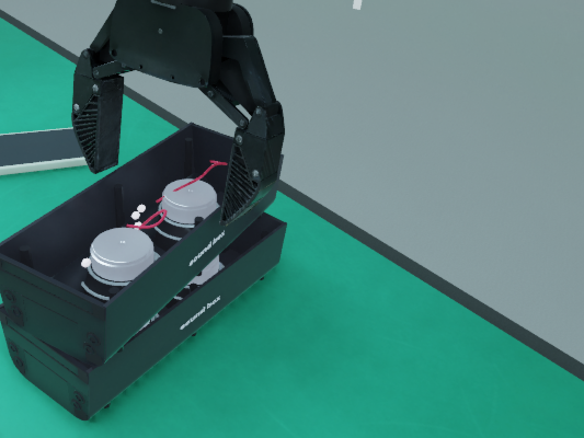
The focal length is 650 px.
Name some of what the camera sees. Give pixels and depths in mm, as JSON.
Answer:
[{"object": "housing", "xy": [151, 249], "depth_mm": 455}]

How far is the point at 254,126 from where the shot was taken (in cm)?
40.7

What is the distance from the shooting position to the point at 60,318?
1.320 feet

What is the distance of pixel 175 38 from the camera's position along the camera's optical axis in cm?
39.5

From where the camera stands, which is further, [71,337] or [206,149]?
[206,149]

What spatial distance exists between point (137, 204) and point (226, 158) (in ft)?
0.290

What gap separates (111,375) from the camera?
1.425ft

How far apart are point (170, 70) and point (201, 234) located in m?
0.115

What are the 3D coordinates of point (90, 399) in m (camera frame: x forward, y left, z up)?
(0.427, 0.133, -0.118)

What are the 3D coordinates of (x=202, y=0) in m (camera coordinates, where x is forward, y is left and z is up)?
(0.388, 0.054, 0.131)

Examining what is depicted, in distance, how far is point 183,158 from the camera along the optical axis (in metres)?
0.568

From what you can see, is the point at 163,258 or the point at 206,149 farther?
the point at 206,149

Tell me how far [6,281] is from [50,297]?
0.039 metres

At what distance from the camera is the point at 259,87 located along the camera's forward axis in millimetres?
402

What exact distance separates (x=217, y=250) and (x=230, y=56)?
0.507 ft

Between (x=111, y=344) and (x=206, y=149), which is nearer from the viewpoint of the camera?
(x=111, y=344)

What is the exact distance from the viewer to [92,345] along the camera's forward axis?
15.76 inches

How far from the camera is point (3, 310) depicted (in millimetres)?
448
